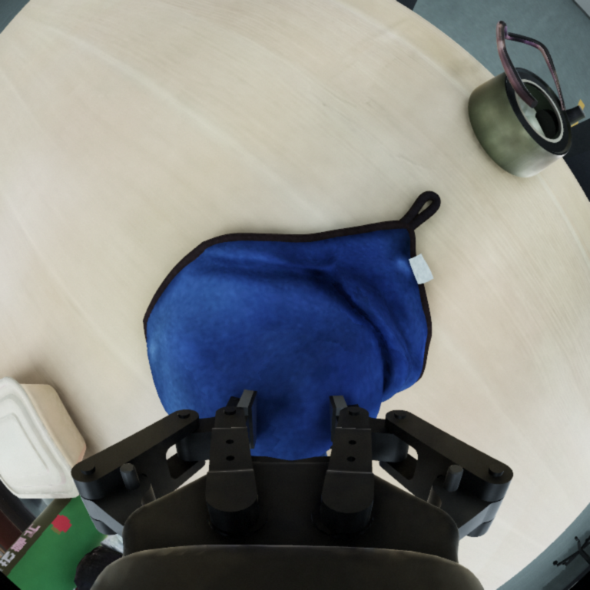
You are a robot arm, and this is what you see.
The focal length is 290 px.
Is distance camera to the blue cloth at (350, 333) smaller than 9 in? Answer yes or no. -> Yes
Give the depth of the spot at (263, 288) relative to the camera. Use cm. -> ~17.6 cm
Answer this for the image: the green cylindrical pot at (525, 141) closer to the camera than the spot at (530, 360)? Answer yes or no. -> Yes
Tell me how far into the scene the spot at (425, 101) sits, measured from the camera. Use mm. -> ~190 mm
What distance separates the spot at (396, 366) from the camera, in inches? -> ~6.0 in
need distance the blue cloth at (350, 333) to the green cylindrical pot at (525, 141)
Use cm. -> ~19.7 cm
